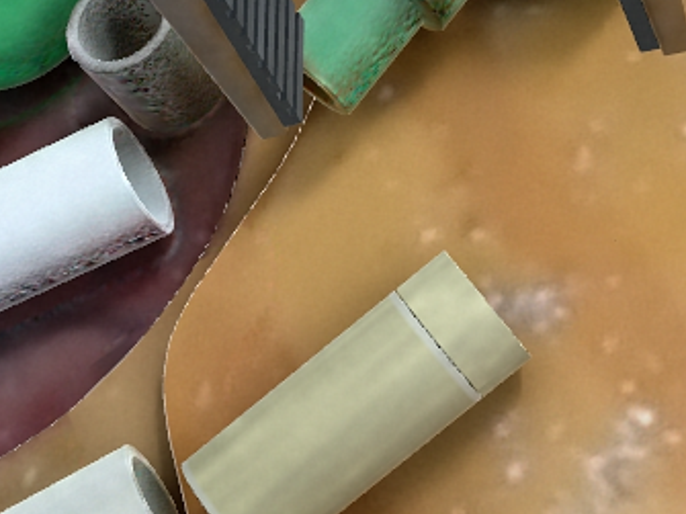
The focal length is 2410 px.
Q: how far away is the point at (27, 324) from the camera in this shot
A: 497 mm
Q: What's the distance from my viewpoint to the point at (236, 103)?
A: 370 mm
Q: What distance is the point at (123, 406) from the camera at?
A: 468 mm
